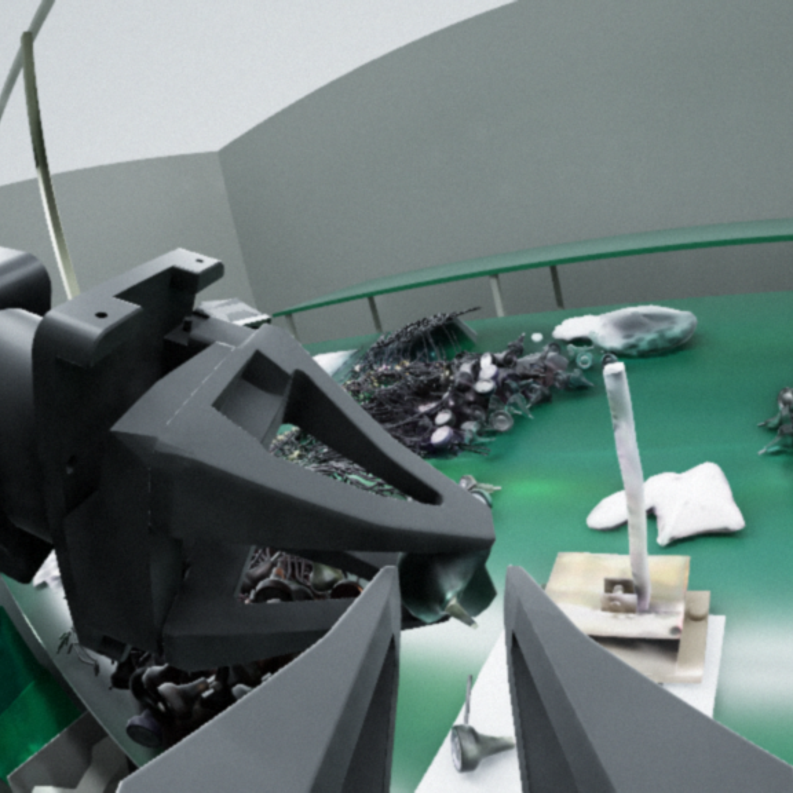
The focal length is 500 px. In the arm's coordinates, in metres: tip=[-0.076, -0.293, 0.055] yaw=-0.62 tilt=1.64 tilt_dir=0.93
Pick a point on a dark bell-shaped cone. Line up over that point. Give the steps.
Dark bell-shaped cone: at (464, 734)
Where the gripper would land: (456, 600)
Gap right in the picture ≈ -0.027 m
Gap up in the picture ≈ 0.057 m, after correcting for the viewing angle (in raw pixels, the point is below the landing spot)
Picture right, in the arm's axes = (cos(yaw), sin(yaw)) = (cos(-0.62), sin(-0.62)) = (0.814, -0.581)
Picture up, in the arm's axes = (-sin(yaw), cos(yaw)) = (0.581, 0.814)
Move = gap right × picture right + gap up × picture up = -0.027 × (0.814, -0.581) + 0.057 × (0.581, 0.814) = (0.011, 0.062) m
Goal = tip + move = (-0.076, -0.293) + (0.011, 0.062) = (-0.065, -0.231) m
Length of the move = √(0.011² + 0.062²) = 0.063 m
Lined up to begin with (within 0.02 m)? 0.063 ≥ 0.02, so no
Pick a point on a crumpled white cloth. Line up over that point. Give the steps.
Crumpled white cloth: at (687, 494)
Where the gripper would land: (456, 600)
Gap right in the picture ≈ 0.151 m
Gap up in the picture ≈ 0.216 m
Picture right, in the arm's axes = (cos(yaw), sin(yaw)) = (cos(-0.62), sin(-0.62)) = (0.814, -0.581)
Picture up, in the arm's axes = (-sin(yaw), cos(yaw)) = (0.581, 0.814)
Move = gap right × picture right + gap up × picture up = 0.151 × (0.814, -0.581) + 0.216 × (0.581, 0.814) = (0.248, 0.088) m
Goal = tip + move = (-0.076, -0.293) + (0.248, 0.088) = (0.172, -0.205) m
Length of the move = √(0.248² + 0.088²) = 0.263 m
Lined up to begin with (within 0.02 m)? 0.263 ≥ 0.02, so no
